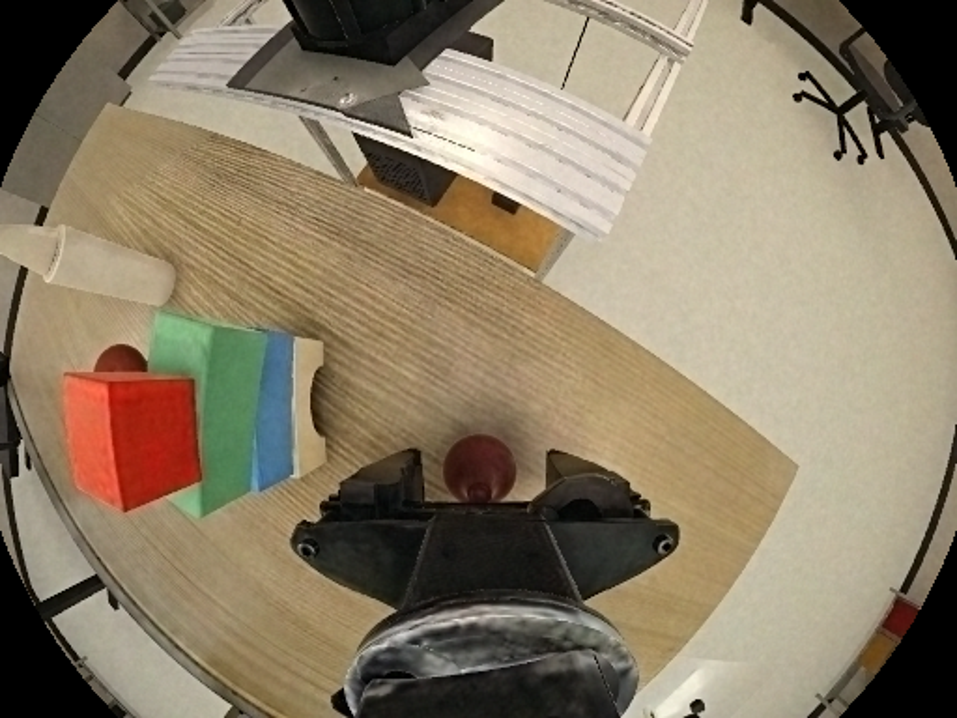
how much do i slide the jaws over and up or down so they're lined up on the point at [627, 445]
Answer:
Right 70 millimeters, up 8 millimeters.
How far should the hand move laterally to line up with the point at [264, 240]?
Answer:
Left 120 millimeters.
How far forward of the tool tip is the point at [339, 391], along the tool axis?
Answer:
17 millimeters.
From the wrist cam's point of view, where is the point at [339, 391] relative to the gripper's aim, horizontally and vertically?
Answer:
Left 69 millimeters, up 35 millimeters.
